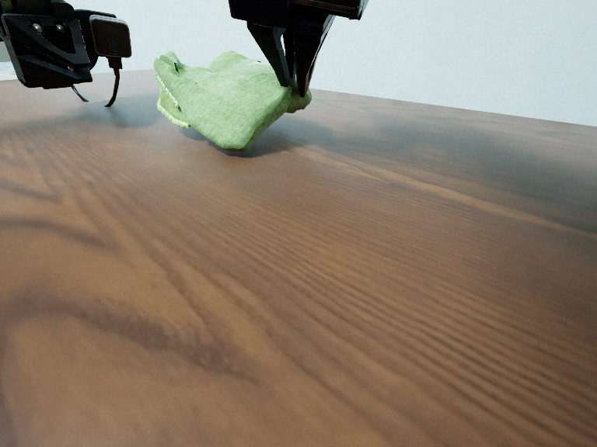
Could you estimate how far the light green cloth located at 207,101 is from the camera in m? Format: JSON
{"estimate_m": 0.280}
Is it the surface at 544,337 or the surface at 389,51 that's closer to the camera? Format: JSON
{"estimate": "surface at 544,337"}
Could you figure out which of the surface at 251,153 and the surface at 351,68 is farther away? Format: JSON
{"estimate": "surface at 351,68"}
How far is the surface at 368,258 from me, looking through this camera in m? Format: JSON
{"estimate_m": 0.155}
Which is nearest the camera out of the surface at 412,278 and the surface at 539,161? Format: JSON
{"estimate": "surface at 412,278"}
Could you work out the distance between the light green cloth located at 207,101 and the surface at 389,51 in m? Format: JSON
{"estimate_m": 0.389}
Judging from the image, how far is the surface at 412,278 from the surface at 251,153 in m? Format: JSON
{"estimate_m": 0.204}
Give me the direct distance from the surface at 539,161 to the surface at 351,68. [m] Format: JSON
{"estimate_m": 0.401}
